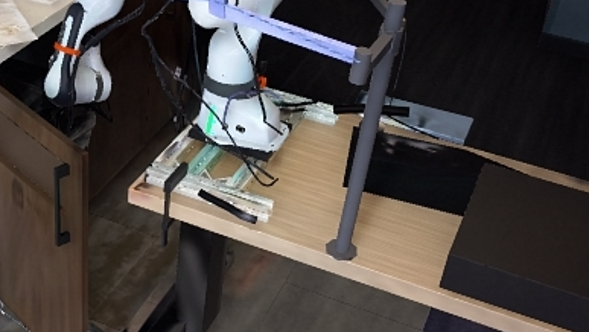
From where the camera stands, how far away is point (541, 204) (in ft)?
6.679

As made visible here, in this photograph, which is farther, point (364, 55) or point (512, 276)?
point (512, 276)

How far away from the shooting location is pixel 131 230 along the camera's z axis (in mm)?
3097

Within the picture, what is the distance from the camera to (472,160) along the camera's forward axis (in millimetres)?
2320

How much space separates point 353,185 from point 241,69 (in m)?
0.426

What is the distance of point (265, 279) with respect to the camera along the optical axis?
298.9 cm

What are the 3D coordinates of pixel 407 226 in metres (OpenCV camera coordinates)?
(0.246, 0.133, 2.060)

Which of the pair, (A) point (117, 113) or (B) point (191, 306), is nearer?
(B) point (191, 306)

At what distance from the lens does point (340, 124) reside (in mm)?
2396

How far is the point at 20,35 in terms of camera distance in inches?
90.29

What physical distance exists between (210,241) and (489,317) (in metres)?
0.780

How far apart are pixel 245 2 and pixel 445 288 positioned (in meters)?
0.732

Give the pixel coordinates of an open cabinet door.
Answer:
[29,285]

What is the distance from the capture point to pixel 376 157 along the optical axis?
2276 millimetres

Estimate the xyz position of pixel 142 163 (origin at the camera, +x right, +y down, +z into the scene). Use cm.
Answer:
(-57.7, -1.0, 344.9)

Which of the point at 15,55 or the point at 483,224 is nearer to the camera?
the point at 483,224

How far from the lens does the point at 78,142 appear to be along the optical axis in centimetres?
257.6

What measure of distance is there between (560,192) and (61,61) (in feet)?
3.954
